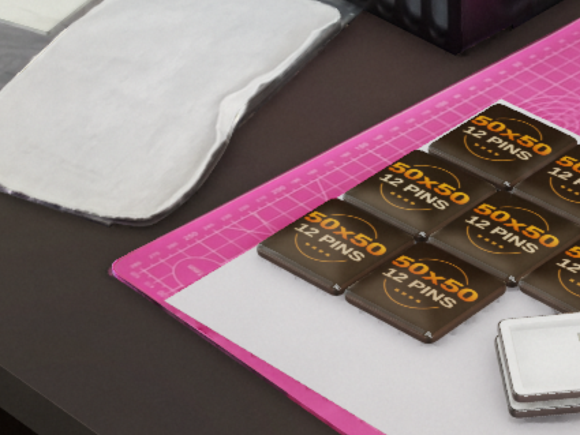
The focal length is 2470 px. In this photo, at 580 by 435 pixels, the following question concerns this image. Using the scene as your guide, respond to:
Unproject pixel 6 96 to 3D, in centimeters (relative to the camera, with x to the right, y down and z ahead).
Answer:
(-13.4, -5.8, 118.3)

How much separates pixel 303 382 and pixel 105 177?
0.578 ft

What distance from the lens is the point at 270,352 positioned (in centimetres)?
100.9

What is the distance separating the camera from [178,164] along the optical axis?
1.125 metres

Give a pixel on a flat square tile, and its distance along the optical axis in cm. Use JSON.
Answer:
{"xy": [564, 288], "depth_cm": 102.1}

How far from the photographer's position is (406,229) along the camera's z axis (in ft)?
3.498

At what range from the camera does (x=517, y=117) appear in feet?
3.707

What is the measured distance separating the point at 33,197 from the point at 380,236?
16.3cm

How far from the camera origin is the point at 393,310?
1017mm

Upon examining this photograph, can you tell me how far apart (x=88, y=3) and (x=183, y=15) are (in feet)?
0.180

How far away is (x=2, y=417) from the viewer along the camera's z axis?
1.739m

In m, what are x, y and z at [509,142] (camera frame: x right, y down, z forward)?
(0.099, -0.034, 1.113)

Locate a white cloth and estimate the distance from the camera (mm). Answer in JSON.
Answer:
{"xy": [111, 149], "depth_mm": 1138}

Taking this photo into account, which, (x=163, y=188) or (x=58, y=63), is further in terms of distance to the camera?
(x=58, y=63)

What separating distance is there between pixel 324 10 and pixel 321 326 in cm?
25.1

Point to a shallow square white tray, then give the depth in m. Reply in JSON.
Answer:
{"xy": [554, 344], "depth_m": 0.985}

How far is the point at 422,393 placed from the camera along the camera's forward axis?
98.1 centimetres

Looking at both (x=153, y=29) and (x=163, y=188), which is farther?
(x=153, y=29)

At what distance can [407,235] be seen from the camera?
106.1 cm
